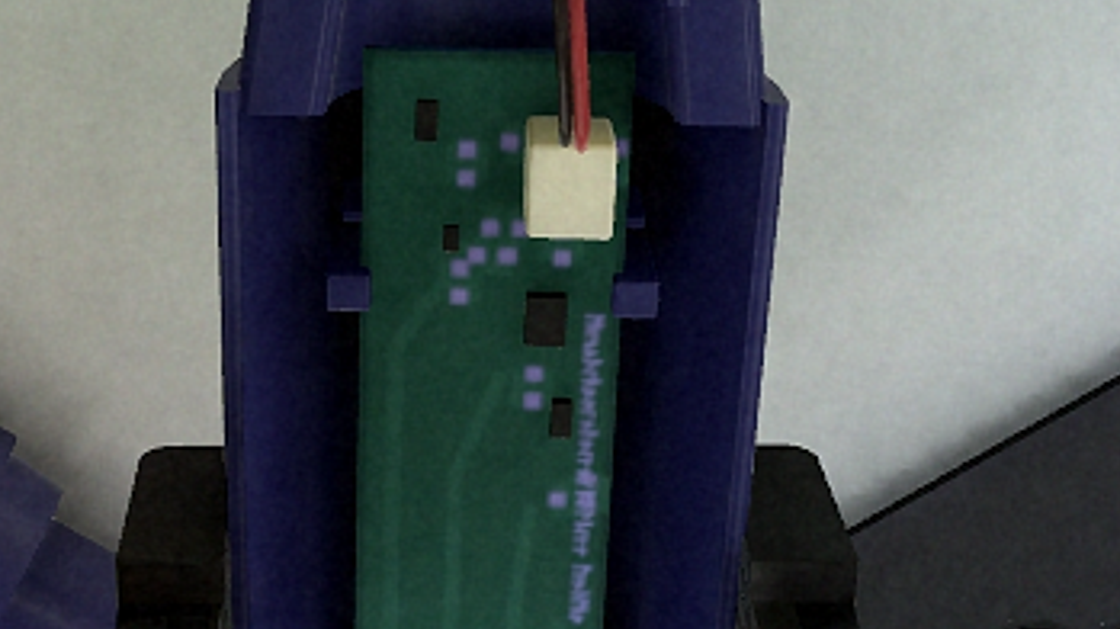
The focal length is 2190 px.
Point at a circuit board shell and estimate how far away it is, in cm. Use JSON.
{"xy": [450, 418], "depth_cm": 16.2}
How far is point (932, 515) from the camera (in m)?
0.251
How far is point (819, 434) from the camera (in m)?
0.252
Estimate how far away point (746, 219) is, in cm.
15.3
